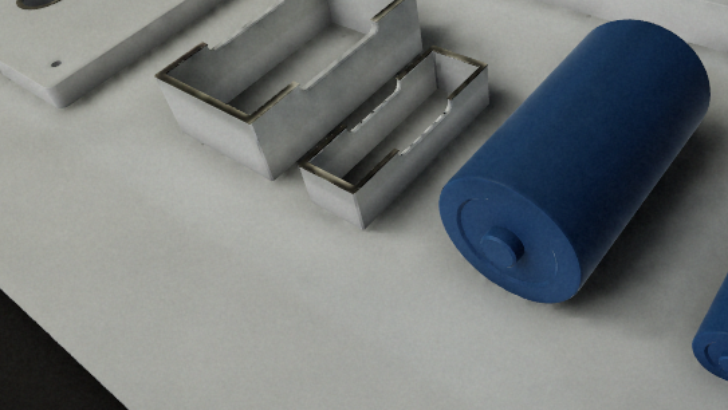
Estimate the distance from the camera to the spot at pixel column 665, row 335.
Roughly 5.1 inches.

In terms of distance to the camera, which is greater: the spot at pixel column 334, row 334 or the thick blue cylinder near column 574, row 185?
That would be the spot at pixel column 334, row 334.

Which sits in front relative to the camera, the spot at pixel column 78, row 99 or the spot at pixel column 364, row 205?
The spot at pixel column 364, row 205 is nearer.

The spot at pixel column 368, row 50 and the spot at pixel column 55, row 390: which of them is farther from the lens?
The spot at pixel column 368, row 50 is further away.

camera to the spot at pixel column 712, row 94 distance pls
Looks like 6.8 inches.

